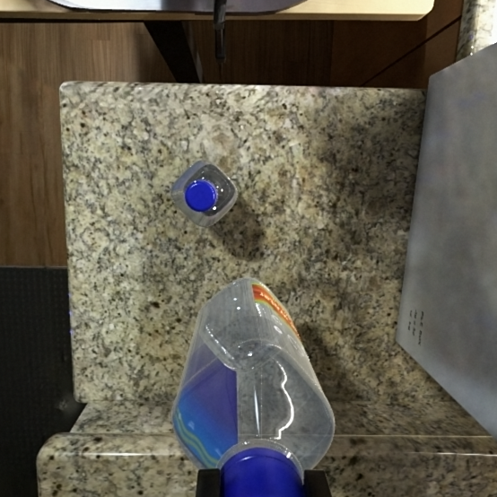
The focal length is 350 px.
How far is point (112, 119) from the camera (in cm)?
49.6
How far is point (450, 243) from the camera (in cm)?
40.9
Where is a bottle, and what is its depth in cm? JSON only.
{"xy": [274, 377], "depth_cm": 14.5}
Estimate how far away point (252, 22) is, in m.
1.341
